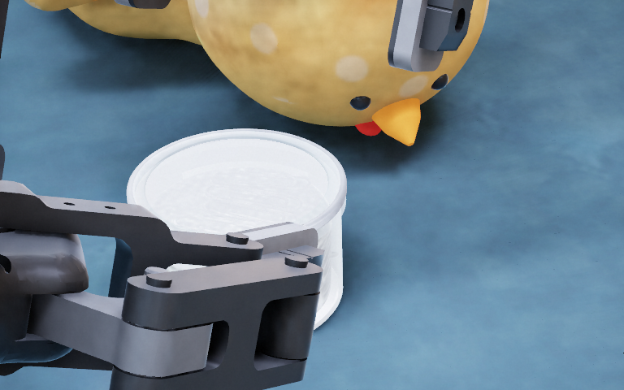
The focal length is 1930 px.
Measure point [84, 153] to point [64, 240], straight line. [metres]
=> 0.220
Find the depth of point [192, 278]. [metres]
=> 0.380
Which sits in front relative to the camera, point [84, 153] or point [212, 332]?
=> point [212, 332]
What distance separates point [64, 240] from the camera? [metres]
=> 0.399
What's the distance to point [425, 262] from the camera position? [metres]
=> 0.559
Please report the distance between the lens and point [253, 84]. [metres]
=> 0.591
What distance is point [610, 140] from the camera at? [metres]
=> 0.615
